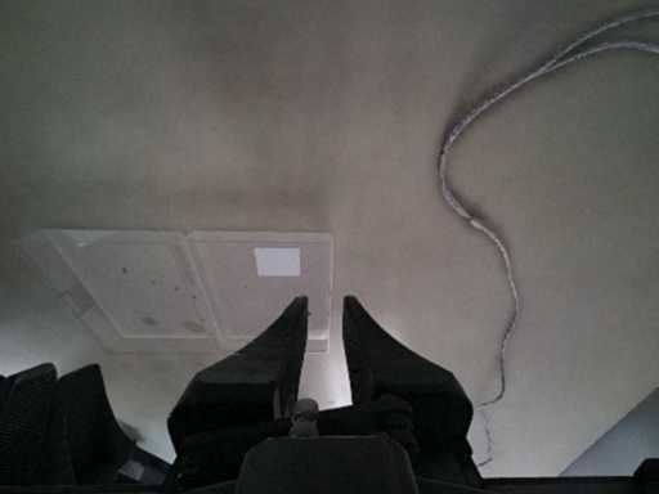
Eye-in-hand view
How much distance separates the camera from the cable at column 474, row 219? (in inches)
About 5.1 inches.
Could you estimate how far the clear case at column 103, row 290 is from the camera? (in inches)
About 6.3 inches.
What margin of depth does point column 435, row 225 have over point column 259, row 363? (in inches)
About 3.1 inches.
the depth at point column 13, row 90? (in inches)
About 3.9 inches.
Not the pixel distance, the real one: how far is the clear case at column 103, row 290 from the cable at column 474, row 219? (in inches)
About 10.4 inches.
